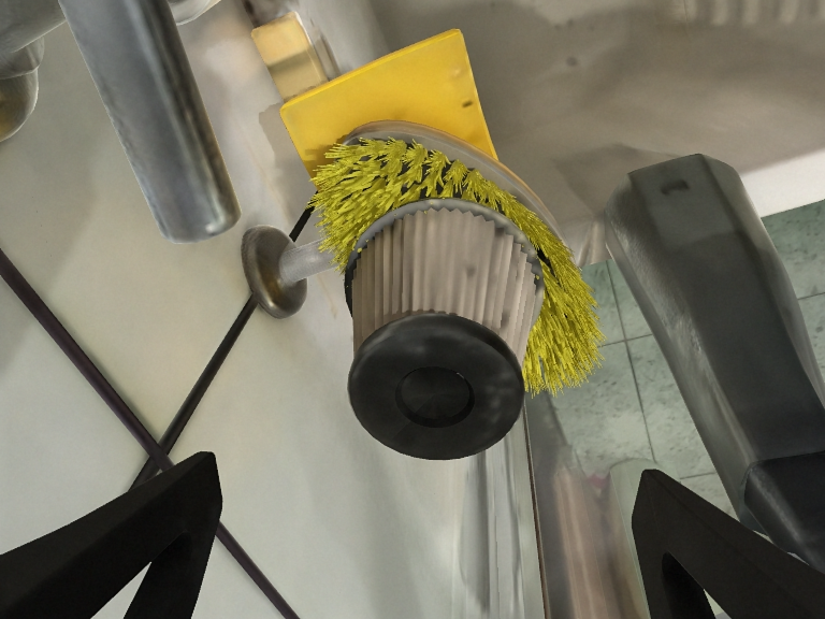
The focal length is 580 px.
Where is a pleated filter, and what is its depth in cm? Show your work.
Pixel: (460, 259)
Edges: (444, 196), (444, 459)
Apparent size = 459 - 196 = 263 px
Physical size ≈ 8.3 cm
Distance = focal length * physical size / apparent size = 580 * 8.3 / 263 = 18.3 cm
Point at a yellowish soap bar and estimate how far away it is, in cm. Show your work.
Pixel: (290, 43)
Edges: (266, 67), (312, 45)
Apparent size = sqrt((312 - 266)^2 + (67 - 45)^2) = 51 px
Physical size ≈ 2.9 cm
Distance = focal length * physical size / apparent size = 580 * 2.9 / 51 = 33.0 cm
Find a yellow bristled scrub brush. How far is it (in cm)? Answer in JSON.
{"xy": [413, 171], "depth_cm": 19.7}
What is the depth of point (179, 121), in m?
0.082
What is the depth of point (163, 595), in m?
0.097
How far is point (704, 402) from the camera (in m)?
0.286
